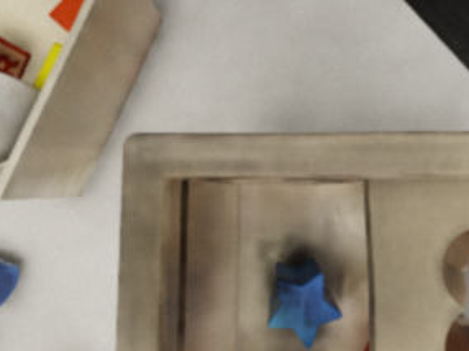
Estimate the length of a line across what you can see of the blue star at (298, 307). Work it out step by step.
Real size ≈ 4.7 cm
Opposite edges: (277, 262), (314, 339)
Size in pixels = sqrt((314 - 277)^2 + (339 - 262)^2) = 85 px
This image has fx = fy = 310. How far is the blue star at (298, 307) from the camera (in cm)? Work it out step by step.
Distance = focal length * real size / size in pixels = 310 * 4.7 / 85 = 17.1 cm
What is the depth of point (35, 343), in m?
0.20
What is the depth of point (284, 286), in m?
0.16
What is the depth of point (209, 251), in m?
0.11
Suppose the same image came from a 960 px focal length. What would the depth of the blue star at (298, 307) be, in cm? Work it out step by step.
Distance = focal length * real size / size in pixels = 960 * 4.7 / 85 = 53.1 cm
